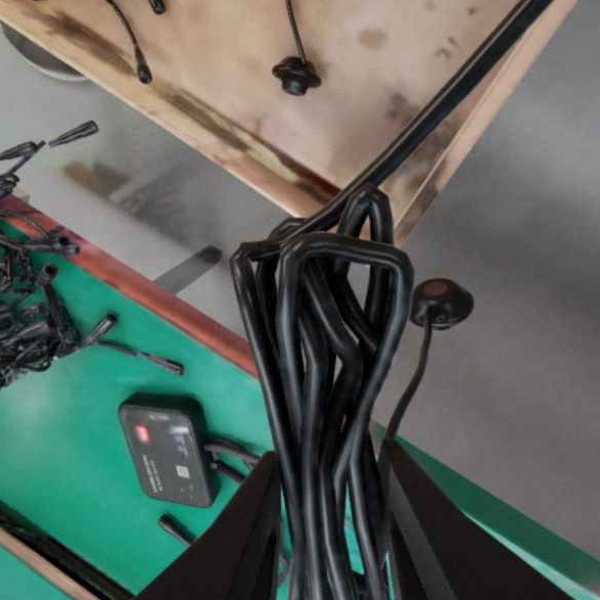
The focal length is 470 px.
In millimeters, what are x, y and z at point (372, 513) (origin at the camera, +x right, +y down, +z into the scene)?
(16, 47, 108)

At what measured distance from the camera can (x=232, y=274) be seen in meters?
0.084

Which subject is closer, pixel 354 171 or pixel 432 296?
pixel 432 296

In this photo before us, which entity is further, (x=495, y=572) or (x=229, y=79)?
(x=229, y=79)

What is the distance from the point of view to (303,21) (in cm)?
36.6

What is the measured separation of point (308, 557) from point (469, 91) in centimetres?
9.4

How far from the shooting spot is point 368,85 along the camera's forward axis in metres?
0.370

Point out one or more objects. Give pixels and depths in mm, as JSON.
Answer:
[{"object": "bundled black cable", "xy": [325, 454], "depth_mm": 95}, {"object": "black control box", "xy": [157, 431], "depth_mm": 407}]

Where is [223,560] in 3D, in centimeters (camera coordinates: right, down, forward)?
(-1.1, 3.6, 7.0)

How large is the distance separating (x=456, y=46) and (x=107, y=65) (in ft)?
1.002

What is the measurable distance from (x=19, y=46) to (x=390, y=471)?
1.437m

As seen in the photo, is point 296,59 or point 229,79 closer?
point 296,59

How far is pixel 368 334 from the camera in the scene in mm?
85

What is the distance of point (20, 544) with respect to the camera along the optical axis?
0.558 meters

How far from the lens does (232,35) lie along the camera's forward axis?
38.9cm

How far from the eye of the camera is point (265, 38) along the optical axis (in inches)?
15.01

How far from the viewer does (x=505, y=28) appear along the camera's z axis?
7.0cm

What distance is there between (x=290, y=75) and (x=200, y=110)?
0.114 m
